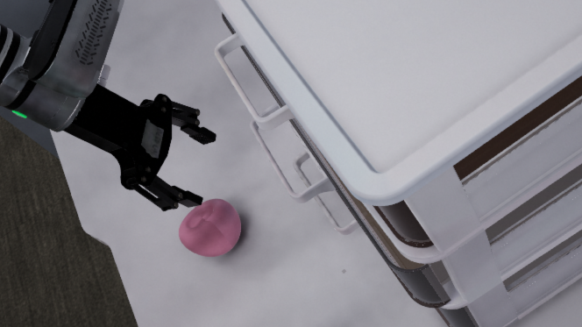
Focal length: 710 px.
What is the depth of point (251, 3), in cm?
51.3
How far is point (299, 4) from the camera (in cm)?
49.3
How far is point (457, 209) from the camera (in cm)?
42.4
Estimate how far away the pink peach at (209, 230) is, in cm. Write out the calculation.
Physical size ≈ 6.3 cm
Edges: (190, 250), (233, 207)
Size in the image = sqrt((233 - 190)^2 + (250 - 207)^2) = 61 px
Distance = focal length * physical size / size in the image = 710 * 6.3 / 61 = 73.3 cm
